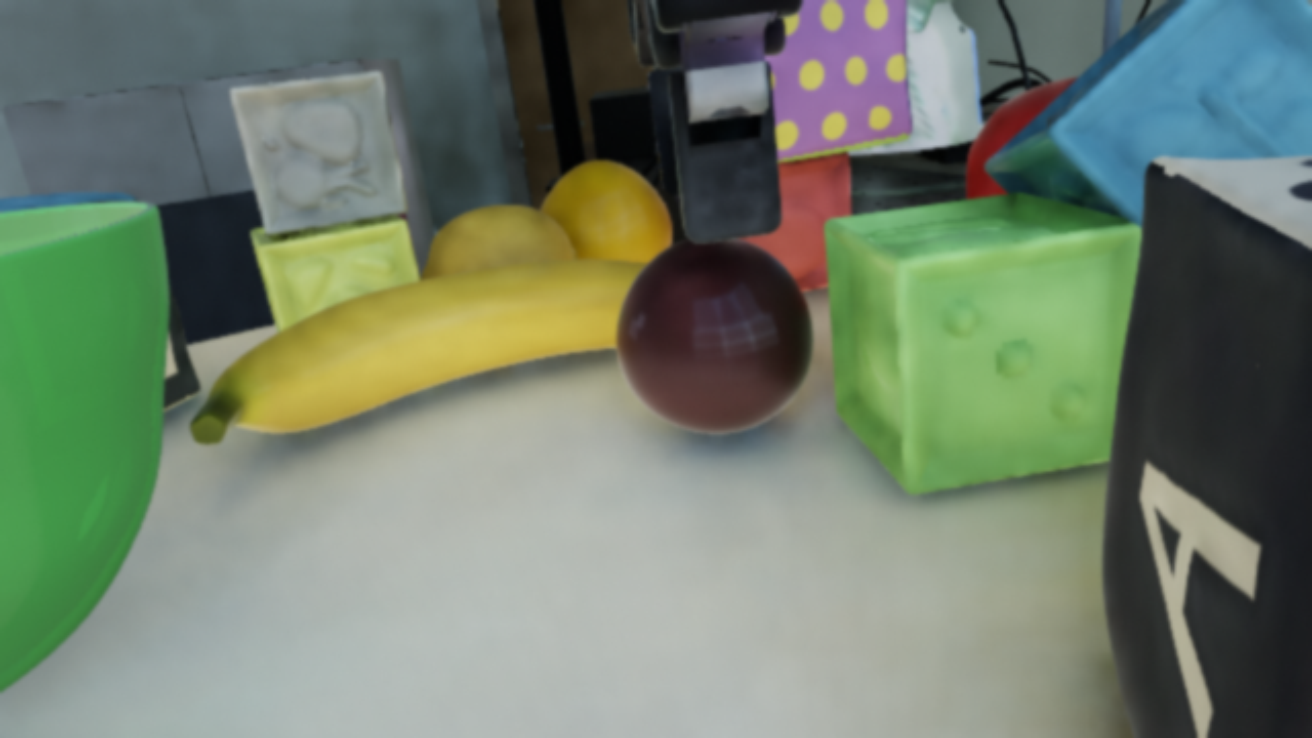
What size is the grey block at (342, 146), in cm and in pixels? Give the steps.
Physical size ≈ 5.4 cm
Opposite edges: (248, 162), (395, 138)
Size in the image = √((395 - 248)² + (162 - 138)²) = 149 px
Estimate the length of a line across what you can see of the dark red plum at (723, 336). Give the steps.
Physical size ≈ 5.3 cm
Opposite edges: (615, 333), (813, 340)
Size in the image = √((813 - 615)² + (340 - 333)²) = 198 px
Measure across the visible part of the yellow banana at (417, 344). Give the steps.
Physical size ≈ 3.6 cm
Opposite edges: (402, 285), (429, 387)
Size in the image = √((429 - 402)² + (387 - 285)²) = 106 px
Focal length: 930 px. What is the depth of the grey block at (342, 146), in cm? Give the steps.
Depth = focal length · physical size / size in the image = 930 · 5.4 / 149 = 33.7 cm
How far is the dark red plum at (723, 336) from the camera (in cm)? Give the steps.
Depth = focal length · physical size / size in the image = 930 · 5.3 / 198 = 24.9 cm
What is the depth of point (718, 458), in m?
0.246
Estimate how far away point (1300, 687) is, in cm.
7.8
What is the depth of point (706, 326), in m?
0.232
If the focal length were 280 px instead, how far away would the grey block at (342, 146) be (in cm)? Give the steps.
Depth = focal length · physical size / size in the image = 280 · 5.4 / 149 = 10.1 cm
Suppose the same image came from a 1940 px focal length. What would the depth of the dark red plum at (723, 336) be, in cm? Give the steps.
Depth = focal length · physical size / size in the image = 1940 · 5.3 / 198 = 51.9 cm
